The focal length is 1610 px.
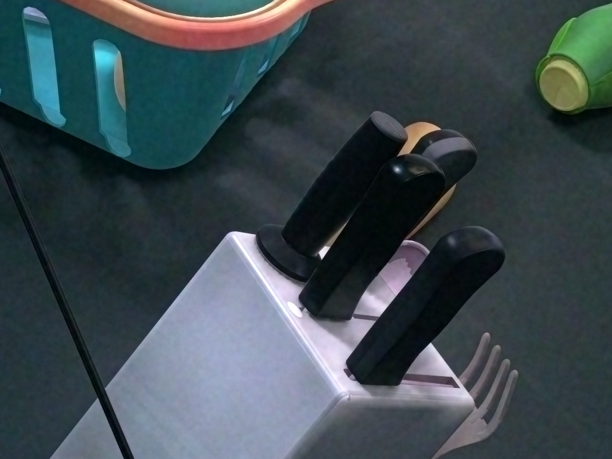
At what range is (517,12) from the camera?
0.792 metres

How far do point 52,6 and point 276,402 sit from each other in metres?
0.221

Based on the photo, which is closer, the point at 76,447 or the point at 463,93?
the point at 76,447

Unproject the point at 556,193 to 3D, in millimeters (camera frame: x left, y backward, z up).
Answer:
(-110, -707, 16)

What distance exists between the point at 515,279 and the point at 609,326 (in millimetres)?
43

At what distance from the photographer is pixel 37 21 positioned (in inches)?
28.83

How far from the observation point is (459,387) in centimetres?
49.1

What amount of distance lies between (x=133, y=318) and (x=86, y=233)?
0.048 meters

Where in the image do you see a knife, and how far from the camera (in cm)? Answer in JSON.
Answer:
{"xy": [372, 219], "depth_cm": 45.5}

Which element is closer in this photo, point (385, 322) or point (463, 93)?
point (385, 322)

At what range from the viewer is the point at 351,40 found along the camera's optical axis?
2.494 feet

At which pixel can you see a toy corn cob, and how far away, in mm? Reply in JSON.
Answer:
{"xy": [590, 70], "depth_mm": 714}

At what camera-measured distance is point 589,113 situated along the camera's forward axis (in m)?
0.747

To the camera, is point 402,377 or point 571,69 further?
point 571,69

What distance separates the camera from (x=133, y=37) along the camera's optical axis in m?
0.601

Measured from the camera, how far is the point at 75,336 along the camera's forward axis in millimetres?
262

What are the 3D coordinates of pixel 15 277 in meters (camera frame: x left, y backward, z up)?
(0.115, -0.633, -0.019)

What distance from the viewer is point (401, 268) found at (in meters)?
0.560

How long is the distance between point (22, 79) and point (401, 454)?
260 millimetres
